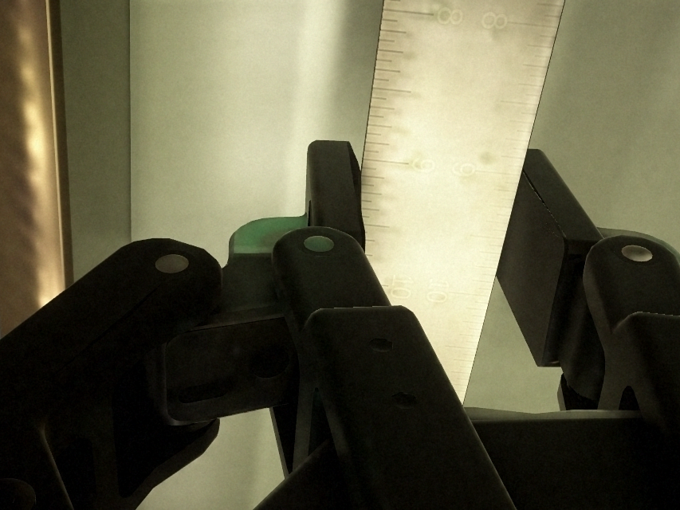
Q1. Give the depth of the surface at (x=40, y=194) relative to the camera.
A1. 18.1 cm.

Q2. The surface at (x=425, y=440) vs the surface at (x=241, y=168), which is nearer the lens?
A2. The surface at (x=425, y=440).

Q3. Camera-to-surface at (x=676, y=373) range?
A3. 9.3 cm.

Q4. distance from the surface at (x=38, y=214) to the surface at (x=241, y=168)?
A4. 9.4 cm.

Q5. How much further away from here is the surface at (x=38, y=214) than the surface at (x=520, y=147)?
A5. 3.5 cm.

